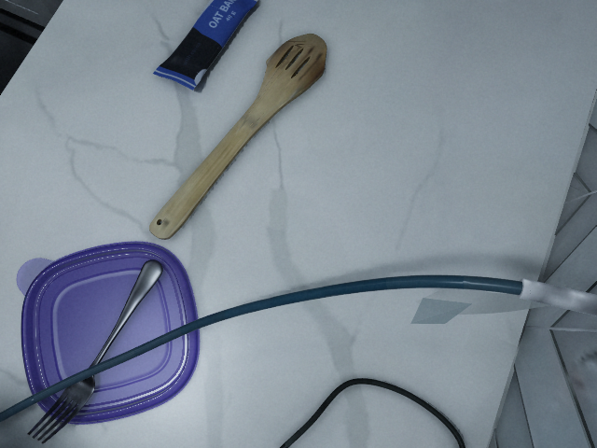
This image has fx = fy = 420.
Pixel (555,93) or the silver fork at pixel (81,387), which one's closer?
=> the silver fork at pixel (81,387)
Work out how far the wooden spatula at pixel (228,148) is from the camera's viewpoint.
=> 46.8 cm
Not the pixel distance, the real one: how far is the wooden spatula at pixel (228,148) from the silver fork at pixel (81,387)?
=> 28.3 cm
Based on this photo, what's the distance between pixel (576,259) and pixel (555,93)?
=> 21.9 cm
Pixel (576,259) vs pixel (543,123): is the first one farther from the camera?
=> no
